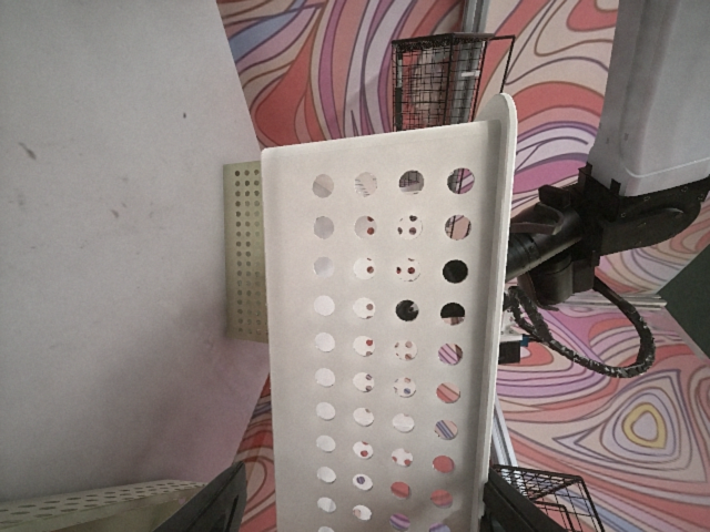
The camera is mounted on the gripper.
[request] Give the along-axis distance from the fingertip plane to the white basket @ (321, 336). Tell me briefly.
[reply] About 8cm along the axis.
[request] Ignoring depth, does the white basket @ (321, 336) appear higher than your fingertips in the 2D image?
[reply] Yes.
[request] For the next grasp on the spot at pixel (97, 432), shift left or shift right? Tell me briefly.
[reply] The spot at pixel (97, 432)? left.
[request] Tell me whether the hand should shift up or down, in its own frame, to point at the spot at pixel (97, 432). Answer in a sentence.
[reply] The gripper should go down.
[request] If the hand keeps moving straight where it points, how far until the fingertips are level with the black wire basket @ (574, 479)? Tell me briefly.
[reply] Still 14cm.
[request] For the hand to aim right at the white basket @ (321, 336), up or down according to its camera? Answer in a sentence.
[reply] I'd say up.
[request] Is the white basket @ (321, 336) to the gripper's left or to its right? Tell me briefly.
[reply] Left!
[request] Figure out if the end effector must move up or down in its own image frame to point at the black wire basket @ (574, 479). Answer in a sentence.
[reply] Go down.
